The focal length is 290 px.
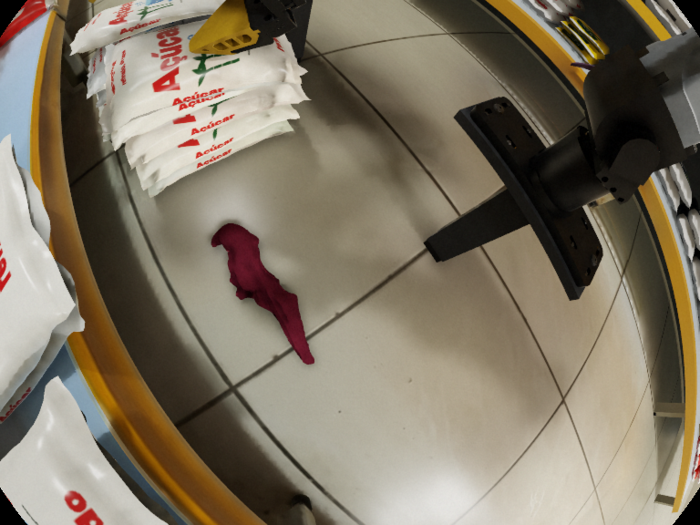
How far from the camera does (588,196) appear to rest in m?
0.173

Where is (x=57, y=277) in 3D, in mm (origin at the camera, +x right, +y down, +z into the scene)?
(-150, 8, 92)

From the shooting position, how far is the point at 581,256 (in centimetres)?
21.0

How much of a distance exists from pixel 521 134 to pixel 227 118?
32.7cm

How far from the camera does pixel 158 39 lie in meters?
0.193

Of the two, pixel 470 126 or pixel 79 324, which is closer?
pixel 79 324

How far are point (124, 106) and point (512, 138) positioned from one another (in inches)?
14.54

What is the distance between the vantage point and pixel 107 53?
0.187 metres

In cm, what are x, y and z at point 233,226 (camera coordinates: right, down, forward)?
(-15.4, -4.8, 35.7)

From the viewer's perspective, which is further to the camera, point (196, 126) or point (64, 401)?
point (196, 126)

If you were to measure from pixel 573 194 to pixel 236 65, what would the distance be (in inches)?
13.31

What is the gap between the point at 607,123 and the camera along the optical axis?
0.112m

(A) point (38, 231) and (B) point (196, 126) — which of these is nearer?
(A) point (38, 231)

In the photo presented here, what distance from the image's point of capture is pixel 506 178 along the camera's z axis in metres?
0.223

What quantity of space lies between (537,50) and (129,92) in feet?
4.258

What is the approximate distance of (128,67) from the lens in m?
0.182

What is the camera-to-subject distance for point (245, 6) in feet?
0.450
